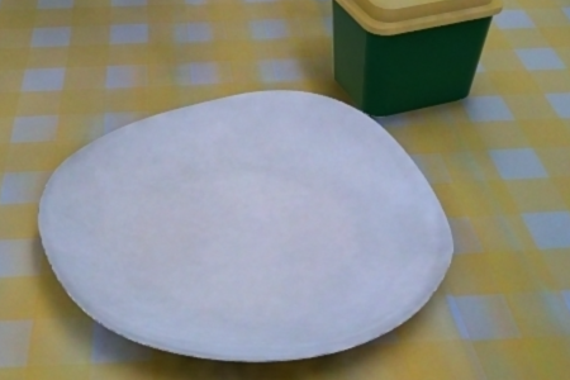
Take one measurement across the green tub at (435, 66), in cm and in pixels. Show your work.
True size ≈ 8.6 cm
Edges: (333, 55), (476, 70)
Apparent size = √((476 - 333)² + (70 - 55)²) = 144 px
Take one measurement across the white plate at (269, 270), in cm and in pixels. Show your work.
True size ≈ 19.4 cm
Edges: (58, 280), (430, 187)
Apparent size = √((430 - 58)² + (280 - 187)²) = 383 px
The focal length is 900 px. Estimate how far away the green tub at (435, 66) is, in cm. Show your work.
Distance = focal length × true size / apparent size = 900 × 8.6 / 144 = 53.8 cm
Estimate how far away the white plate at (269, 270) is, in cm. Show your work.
Distance = focal length × true size / apparent size = 900 × 19.4 / 383 = 45.6 cm
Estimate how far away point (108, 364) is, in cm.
38.8
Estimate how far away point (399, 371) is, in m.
0.383
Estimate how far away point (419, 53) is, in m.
0.514
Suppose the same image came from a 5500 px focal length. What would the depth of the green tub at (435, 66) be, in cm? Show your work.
Distance = focal length × true size / apparent size = 5500 × 8.6 / 144 = 328.5 cm
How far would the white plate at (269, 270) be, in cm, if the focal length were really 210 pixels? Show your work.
Distance = focal length × true size / apparent size = 210 × 19.4 / 383 = 10.6 cm
